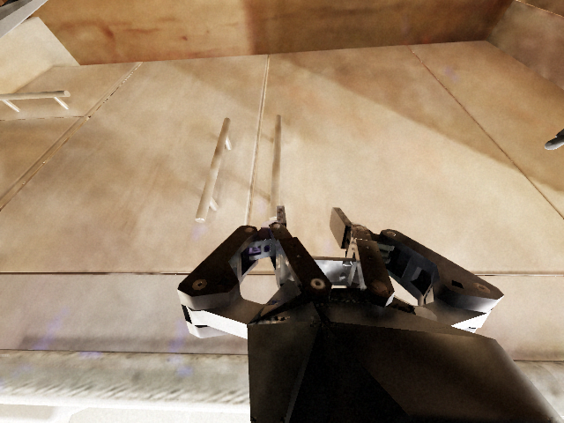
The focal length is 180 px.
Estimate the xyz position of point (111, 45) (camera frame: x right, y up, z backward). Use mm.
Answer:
(-581, 566, -600)

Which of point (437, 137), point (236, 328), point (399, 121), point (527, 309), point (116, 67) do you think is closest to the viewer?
point (236, 328)

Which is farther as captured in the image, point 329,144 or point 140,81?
point 140,81

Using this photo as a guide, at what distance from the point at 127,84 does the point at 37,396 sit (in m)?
0.637

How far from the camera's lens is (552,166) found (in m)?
0.264

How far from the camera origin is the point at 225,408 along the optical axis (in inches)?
5.54

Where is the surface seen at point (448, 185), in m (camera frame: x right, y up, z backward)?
(0.241, 0.038, -0.254)

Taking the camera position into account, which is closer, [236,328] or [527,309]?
[236,328]

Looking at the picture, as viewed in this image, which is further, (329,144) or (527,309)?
(329,144)

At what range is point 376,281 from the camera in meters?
0.073

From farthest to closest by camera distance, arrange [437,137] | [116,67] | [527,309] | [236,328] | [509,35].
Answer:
[116,67], [509,35], [437,137], [527,309], [236,328]

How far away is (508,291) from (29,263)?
1.858ft

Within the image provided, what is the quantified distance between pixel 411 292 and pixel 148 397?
0.715 feet

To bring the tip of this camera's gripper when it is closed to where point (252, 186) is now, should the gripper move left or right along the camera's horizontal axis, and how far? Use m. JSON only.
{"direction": "left", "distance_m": 0.070}

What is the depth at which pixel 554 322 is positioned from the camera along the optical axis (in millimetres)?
169

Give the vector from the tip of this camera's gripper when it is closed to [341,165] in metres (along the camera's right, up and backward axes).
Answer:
(0.072, 0.078, -0.116)

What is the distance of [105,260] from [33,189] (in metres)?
0.229

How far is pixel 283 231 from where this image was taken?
114mm

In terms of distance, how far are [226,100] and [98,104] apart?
322 mm

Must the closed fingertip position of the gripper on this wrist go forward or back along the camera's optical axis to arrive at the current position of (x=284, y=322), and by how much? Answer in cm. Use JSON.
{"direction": "back", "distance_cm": 12.0}

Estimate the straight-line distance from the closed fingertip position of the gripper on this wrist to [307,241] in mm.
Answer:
64

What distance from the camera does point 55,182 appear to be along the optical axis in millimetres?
301

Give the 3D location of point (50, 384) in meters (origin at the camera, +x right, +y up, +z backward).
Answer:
(-0.200, -0.150, -0.152)

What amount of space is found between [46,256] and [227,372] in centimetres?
28.8

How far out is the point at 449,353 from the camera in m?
0.037

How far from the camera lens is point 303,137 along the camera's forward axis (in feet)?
1.066

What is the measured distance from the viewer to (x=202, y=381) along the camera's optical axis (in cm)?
14.8
